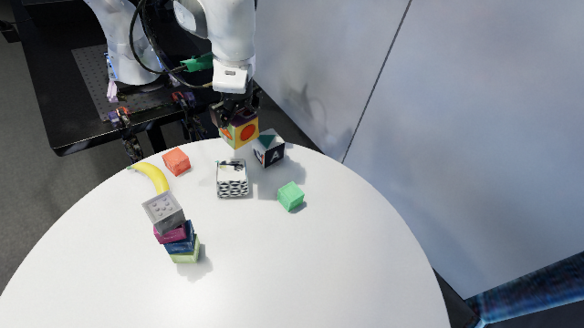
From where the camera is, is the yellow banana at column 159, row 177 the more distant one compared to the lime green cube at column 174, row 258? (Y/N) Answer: Y.
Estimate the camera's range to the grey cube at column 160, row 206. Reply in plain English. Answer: In this image, the depth of the grey cube at column 160, row 206 is roughly 0.523 metres.
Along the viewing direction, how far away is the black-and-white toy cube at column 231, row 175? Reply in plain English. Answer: The depth of the black-and-white toy cube at column 231, row 175 is 0.743 metres.
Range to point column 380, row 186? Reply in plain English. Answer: Seen from the camera, point column 380, row 186 lies at a depth of 1.590 metres.
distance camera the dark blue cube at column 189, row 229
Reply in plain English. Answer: The camera sees the dark blue cube at column 189, row 229 at a depth of 0.608 metres.
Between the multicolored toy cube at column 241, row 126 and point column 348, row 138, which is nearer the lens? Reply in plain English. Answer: Between point column 348, row 138 and the multicolored toy cube at column 241, row 126, the lens is nearest to the multicolored toy cube at column 241, row 126.
